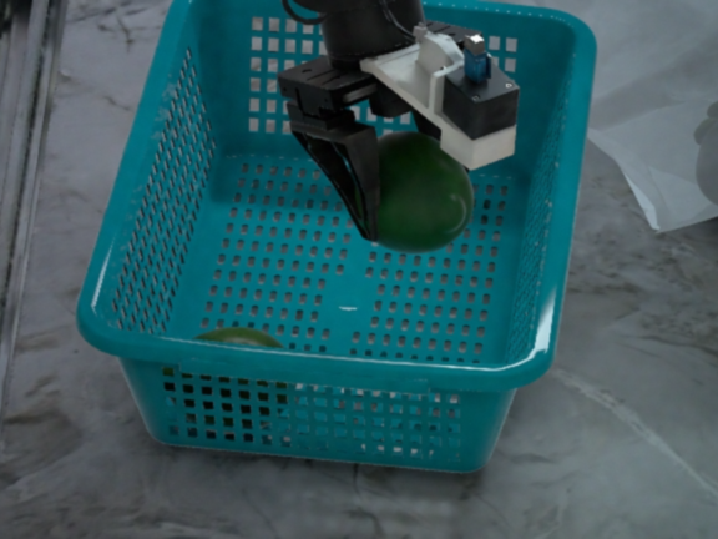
> What is the Euclidean distance between the teal plastic basket at column 539, row 141 and the spot at pixel column 617, row 194 in metres?
0.06 meters
> quick q: the teal plastic basket at column 539, row 141 under 3 meters from the cam?
yes
> Tell me the distance from the viewpoint to the spot at pixel column 566, row 106. Answer in metres.
2.03 meters
> distance the spot at pixel column 566, row 106 and the spot at pixel column 532, row 414
Answer in metres.
0.19 meters
> The spot at pixel column 667, row 369 is how far from the camera in metres?
2.01 meters
> Tell me how far into the scene the spot at pixel column 349, row 197 sits, measured from the camera. Answer in metres.
1.92 meters
> How far into the scene is the spot at pixel column 532, row 414, counting from the camera in metres?
1.98 meters
